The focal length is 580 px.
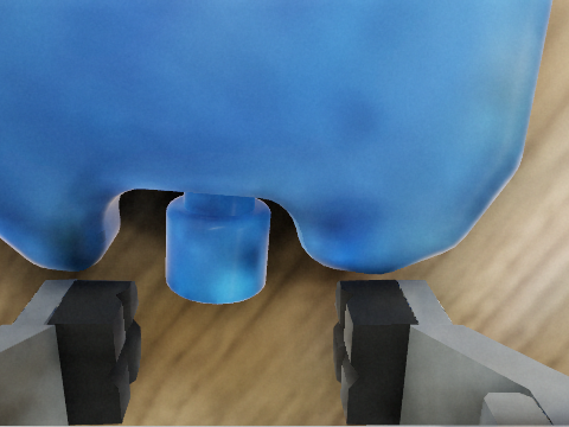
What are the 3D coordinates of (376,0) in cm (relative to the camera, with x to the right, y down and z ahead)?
(1.2, -2.8, 7.8)

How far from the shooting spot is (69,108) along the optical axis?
81 millimetres

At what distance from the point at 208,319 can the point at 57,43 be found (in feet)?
0.201

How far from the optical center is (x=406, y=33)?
0.260ft

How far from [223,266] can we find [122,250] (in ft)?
0.096

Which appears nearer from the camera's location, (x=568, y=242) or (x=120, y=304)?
(x=120, y=304)

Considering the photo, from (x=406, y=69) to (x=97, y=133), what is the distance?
0.044 meters

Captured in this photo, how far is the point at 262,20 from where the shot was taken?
0.078m

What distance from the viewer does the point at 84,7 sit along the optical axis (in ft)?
0.250

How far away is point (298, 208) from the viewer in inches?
3.46

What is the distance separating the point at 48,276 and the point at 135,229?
21 millimetres

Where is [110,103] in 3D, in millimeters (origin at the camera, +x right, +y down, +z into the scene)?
(-25, -15, 81)

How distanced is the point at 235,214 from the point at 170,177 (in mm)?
13

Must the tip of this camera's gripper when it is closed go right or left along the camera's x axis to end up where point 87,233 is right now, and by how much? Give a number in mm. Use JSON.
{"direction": "left", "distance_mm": 22}

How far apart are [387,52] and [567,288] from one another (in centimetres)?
6.7

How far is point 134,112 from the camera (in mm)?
81

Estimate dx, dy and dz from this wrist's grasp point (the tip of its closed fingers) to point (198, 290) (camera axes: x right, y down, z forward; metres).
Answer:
(-0.005, -0.005, -0.010)

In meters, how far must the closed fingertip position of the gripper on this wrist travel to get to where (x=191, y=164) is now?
0.032

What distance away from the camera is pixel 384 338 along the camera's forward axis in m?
0.085

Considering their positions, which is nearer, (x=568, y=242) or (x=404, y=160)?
(x=404, y=160)

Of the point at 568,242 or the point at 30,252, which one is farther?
the point at 568,242

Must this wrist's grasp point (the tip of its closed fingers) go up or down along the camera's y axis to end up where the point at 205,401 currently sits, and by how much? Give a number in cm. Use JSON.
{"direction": "down", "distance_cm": 2.2}

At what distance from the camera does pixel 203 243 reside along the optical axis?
3.55 inches

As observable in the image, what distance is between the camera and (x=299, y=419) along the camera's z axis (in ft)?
0.411

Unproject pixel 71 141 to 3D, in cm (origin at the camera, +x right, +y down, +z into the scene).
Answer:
(-3.1, -1.0, 8.2)
